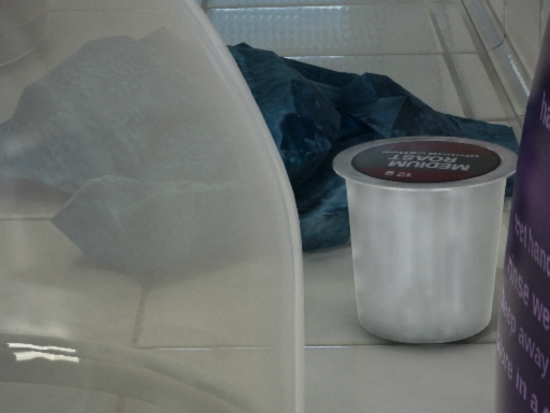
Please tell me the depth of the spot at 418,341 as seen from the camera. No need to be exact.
48cm.
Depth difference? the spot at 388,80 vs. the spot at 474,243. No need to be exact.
16cm.
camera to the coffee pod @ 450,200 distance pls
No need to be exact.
47cm.
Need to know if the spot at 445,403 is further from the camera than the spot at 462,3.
No.
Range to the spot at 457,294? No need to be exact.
48cm.
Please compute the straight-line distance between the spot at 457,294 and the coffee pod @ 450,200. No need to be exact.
3cm.
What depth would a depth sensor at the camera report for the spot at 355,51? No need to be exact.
82cm.
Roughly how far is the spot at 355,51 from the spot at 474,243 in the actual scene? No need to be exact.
35cm.
